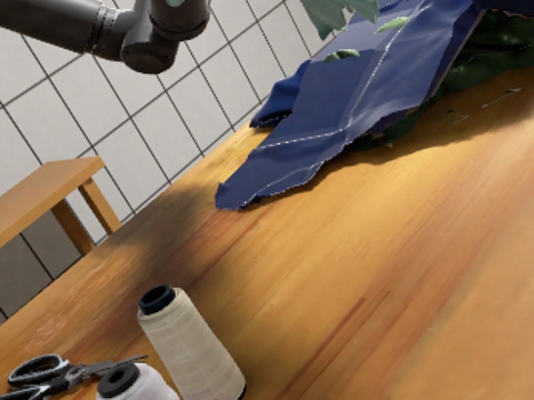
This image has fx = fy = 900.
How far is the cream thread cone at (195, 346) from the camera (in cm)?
77.4
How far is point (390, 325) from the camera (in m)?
0.848
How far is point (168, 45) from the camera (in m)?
1.293
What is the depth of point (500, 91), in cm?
121.8
